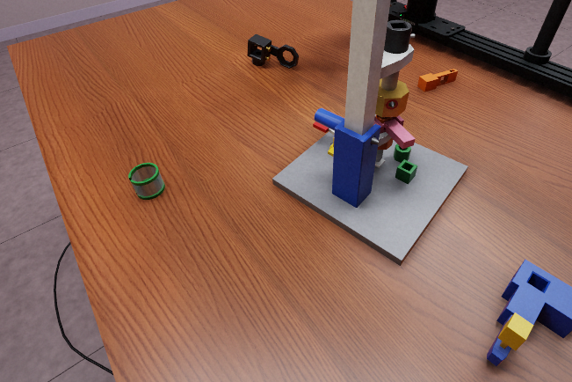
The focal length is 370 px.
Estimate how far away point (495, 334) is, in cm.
35.9
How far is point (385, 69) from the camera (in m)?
0.37
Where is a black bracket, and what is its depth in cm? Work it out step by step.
Position in the image: (256, 56)
Edges: (247, 49), (296, 53)
Size in pixels = sqrt((296 - 247)**2 + (53 - 49)**2) = 49 px
True size ~ 10.2 cm
Depth = focal length * true size / size in pixels = 370 * 10.2 / 49 = 77.0 cm
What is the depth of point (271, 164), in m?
0.55
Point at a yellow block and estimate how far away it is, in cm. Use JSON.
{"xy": [512, 332], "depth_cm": 29.6}
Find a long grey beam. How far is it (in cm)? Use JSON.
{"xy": [366, 25], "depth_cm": 32.4}
